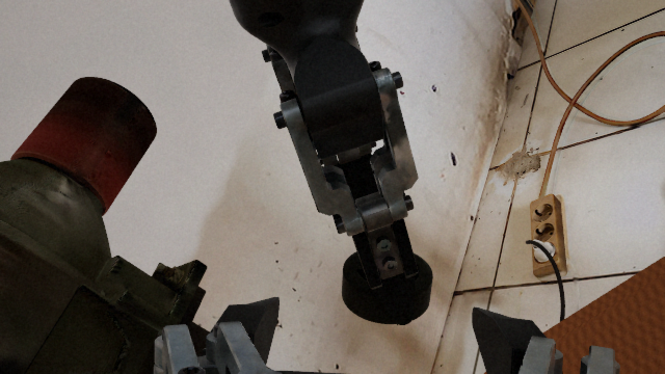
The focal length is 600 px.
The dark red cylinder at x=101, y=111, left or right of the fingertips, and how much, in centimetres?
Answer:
20.7 centimetres left, approximately.
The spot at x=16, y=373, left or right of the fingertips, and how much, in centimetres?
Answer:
21.2 centimetres left, approximately.
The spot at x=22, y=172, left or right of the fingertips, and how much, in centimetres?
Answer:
23.7 centimetres left, approximately.
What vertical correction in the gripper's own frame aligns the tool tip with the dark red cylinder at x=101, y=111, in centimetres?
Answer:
You'd move 7.8 centimetres up.
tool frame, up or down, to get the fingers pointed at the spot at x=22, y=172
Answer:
It's up.
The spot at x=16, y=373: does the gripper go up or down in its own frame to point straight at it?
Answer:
Move the gripper down.
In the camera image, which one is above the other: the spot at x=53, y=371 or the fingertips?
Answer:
In the camera image, the fingertips are above the spot at x=53, y=371.
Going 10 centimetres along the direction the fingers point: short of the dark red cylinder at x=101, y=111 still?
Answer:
yes
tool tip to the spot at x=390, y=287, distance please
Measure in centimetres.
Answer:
The gap is 1.8 centimetres.
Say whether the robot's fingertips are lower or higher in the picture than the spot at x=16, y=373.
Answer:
In the picture, the robot's fingertips appear higher than the spot at x=16, y=373.
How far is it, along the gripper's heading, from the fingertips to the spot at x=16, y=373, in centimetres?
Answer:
Still 11.6 centimetres.
